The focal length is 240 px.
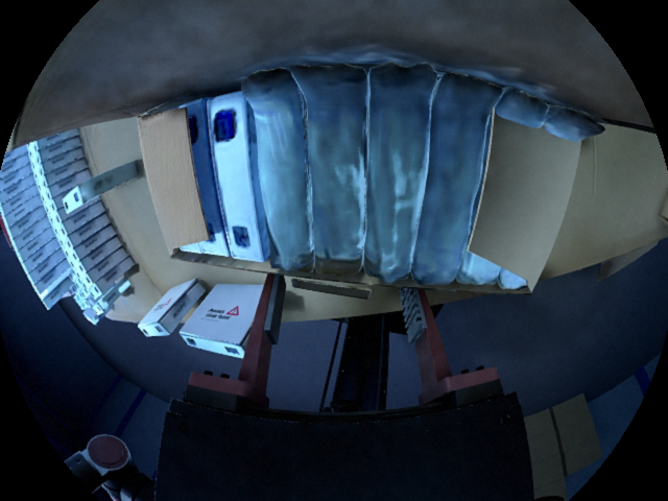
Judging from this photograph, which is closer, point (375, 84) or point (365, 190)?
point (375, 84)

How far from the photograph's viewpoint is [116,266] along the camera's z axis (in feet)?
0.85

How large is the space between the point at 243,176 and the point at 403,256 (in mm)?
79

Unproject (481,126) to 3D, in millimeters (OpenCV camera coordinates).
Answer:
(54, -45, 67)

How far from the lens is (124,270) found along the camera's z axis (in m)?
0.27

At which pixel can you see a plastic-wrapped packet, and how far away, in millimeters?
(291, 227), 104 millimeters

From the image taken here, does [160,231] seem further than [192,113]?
Yes

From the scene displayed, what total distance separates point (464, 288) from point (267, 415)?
103 mm

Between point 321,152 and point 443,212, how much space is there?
5.3cm

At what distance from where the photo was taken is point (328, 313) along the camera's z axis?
0.849ft

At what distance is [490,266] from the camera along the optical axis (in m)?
0.09

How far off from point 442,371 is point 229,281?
0.25m

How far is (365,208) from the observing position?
95 millimetres

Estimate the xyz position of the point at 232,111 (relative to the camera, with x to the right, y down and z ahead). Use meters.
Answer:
(-0.043, -0.059, 0.082)

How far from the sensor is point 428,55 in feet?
0.15

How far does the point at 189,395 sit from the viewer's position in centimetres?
6.8

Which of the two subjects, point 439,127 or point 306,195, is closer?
point 439,127

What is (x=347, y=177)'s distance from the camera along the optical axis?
88 mm
